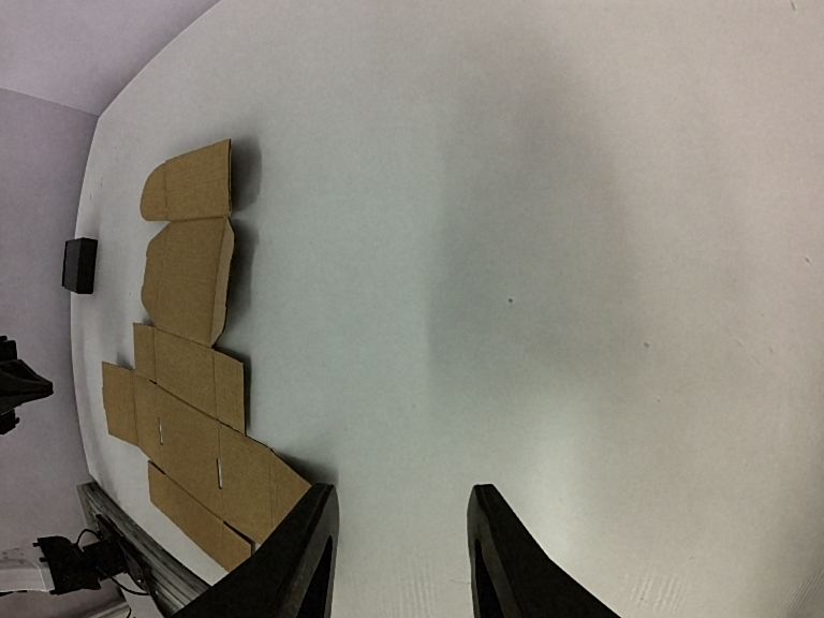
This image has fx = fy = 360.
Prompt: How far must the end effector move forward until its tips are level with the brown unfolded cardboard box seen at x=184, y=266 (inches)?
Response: 7.7

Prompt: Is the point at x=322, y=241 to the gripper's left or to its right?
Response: left

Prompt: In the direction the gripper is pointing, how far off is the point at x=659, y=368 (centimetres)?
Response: 5.2

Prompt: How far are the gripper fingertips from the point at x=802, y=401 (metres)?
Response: 0.195

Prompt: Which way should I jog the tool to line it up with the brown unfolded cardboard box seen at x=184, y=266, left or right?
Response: left

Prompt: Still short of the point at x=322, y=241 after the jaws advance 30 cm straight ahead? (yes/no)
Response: No

